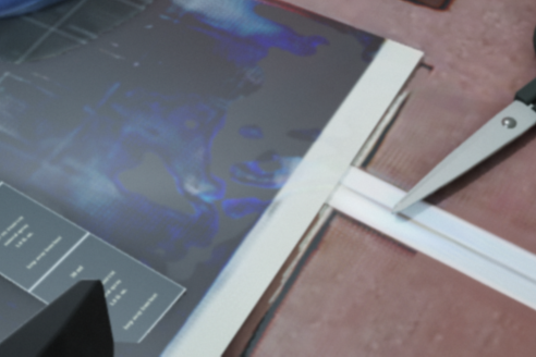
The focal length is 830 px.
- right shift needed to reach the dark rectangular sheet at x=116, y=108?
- no
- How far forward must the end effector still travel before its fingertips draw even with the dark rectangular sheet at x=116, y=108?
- 19.6 centimetres
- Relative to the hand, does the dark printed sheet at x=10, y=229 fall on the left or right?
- left
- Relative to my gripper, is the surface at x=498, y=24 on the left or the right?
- right
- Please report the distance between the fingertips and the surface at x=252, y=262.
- 16.8 centimetres
